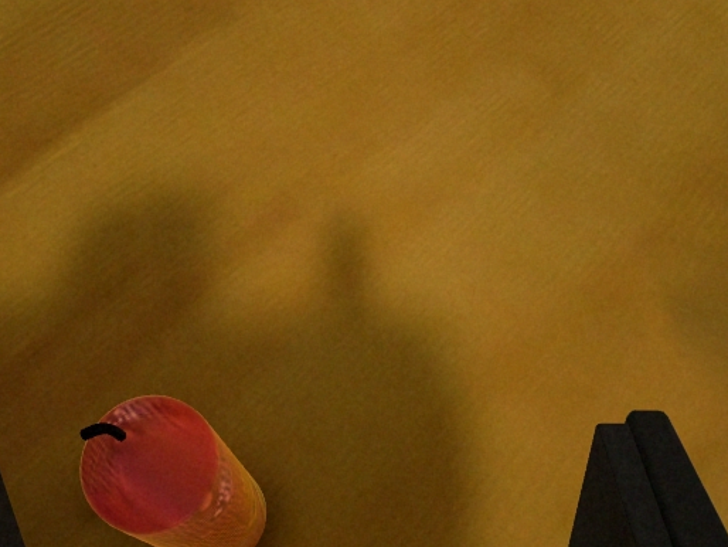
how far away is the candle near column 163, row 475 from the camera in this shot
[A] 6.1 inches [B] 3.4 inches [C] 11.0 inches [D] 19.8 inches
A
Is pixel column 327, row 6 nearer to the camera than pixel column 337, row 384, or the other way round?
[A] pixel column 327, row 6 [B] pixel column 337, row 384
B
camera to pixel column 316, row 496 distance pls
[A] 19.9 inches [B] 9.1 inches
B
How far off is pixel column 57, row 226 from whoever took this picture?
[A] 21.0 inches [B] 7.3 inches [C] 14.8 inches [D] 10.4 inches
D
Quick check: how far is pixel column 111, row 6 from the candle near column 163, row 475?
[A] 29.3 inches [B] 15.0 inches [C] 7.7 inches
C
